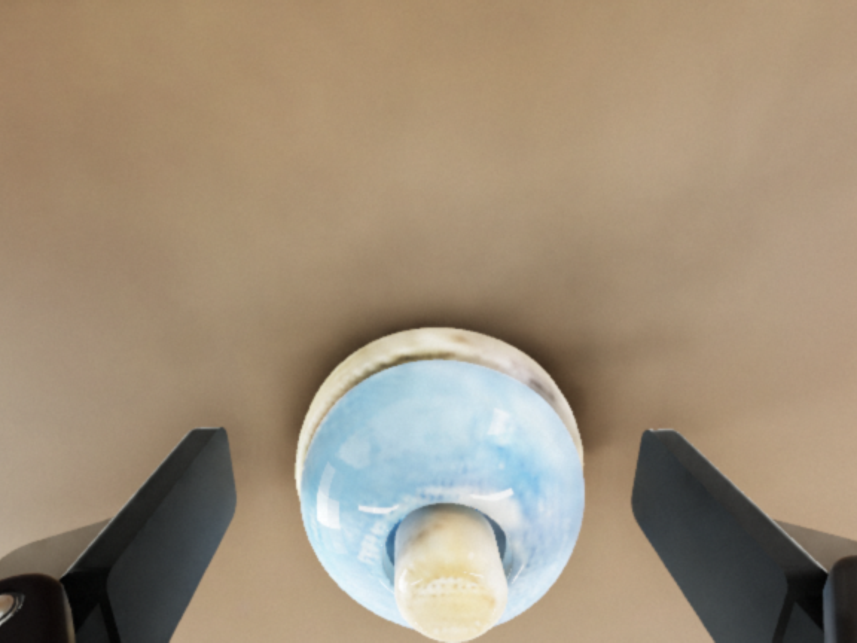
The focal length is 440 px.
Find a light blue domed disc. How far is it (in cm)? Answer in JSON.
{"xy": [448, 465], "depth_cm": 7.5}
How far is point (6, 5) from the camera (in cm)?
8.5
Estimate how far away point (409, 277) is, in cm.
9.9
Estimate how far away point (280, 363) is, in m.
0.105
